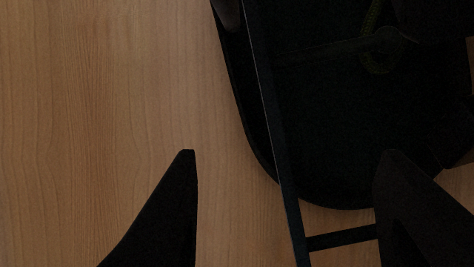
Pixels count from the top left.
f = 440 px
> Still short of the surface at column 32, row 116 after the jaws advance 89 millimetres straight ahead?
yep
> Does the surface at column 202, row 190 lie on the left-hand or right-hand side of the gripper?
Left.
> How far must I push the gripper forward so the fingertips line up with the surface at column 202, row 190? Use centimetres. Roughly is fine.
Looks like 14 centimetres.
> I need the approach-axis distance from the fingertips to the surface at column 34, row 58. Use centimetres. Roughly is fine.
About 20 centimetres along the axis.
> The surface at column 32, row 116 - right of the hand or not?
nope
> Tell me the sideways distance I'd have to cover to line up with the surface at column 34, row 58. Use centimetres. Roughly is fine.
That's 16 centimetres to the left.
